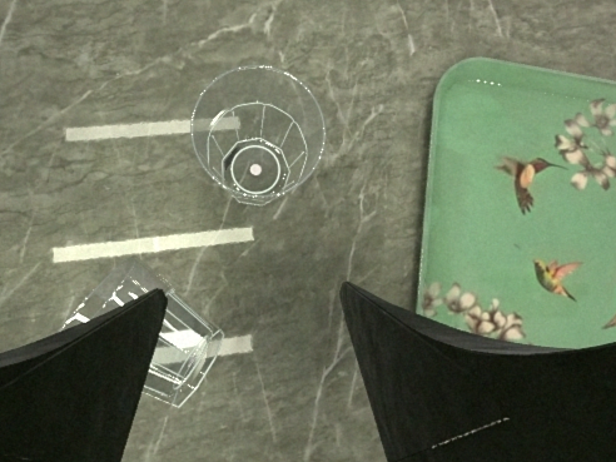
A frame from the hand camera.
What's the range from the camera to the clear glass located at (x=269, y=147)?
26cm.
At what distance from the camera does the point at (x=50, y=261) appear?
22cm.
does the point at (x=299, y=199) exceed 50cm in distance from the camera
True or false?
False.
